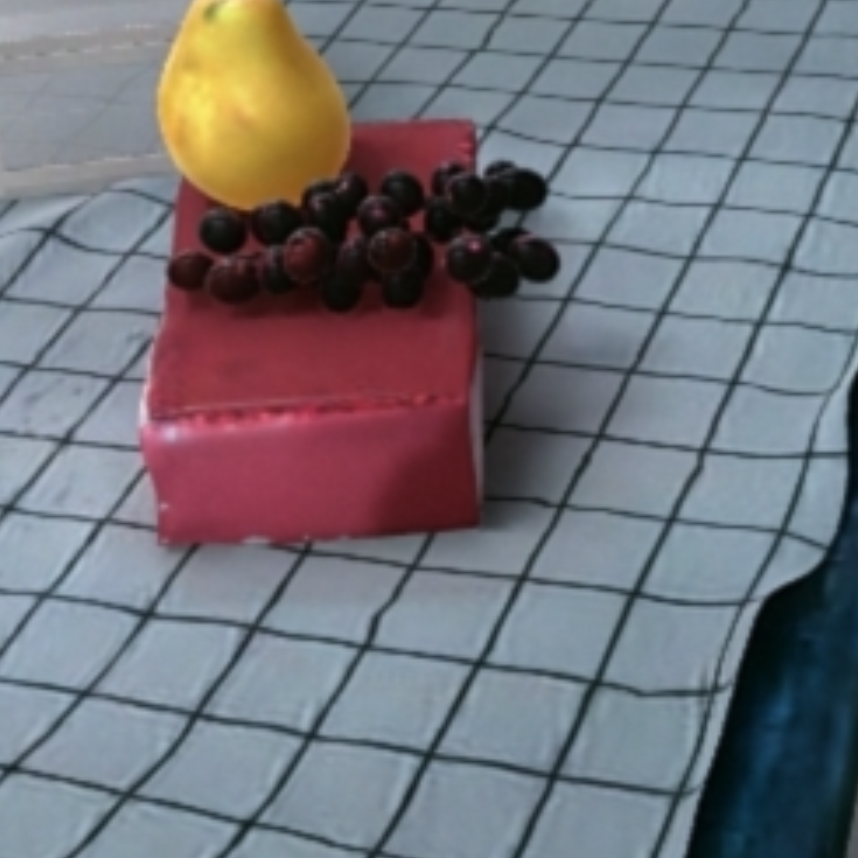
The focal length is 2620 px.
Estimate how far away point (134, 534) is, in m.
0.913
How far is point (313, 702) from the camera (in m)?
0.817
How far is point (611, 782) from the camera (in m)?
0.769
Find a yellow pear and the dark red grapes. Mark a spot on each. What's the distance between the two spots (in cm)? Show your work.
Yellow pear: at (225, 127), depth ≈ 99.1 cm
Dark red grapes: at (499, 271), depth ≈ 92.2 cm
Difference across the image ≈ 11.1 cm
Depth difference = 99.1 − 92.2 = 6.9 cm
Distance = √(difference across the image² + depth difference²) = √(11.1² + 6.9²) = 13.1 cm
